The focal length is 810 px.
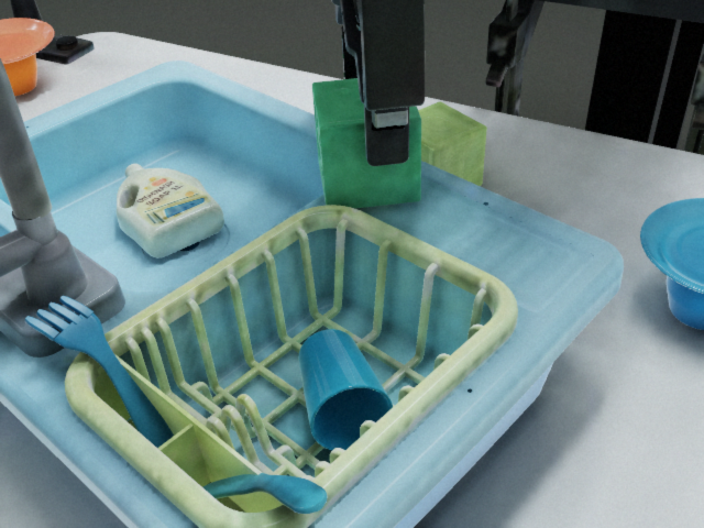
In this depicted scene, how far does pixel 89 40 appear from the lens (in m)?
0.900

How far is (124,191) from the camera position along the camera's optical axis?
0.554m

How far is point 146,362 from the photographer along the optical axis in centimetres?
40.0

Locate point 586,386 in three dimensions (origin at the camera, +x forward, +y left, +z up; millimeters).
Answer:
(482, -139, -73)

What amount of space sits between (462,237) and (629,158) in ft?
0.994

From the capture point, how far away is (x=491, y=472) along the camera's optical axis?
0.436m

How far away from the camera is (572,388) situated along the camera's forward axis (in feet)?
1.577

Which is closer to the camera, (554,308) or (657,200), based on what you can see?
(554,308)

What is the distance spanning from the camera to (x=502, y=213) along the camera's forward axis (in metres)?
0.451

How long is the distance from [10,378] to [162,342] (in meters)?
0.071

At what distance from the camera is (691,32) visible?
138.5 cm

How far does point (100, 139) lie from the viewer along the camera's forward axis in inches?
22.90

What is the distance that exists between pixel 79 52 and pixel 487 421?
0.683m

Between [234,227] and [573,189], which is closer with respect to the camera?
[234,227]

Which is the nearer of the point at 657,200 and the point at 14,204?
the point at 14,204

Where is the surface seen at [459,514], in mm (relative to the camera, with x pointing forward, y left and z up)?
(417, -55, -129)

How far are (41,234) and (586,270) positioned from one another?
0.864 ft
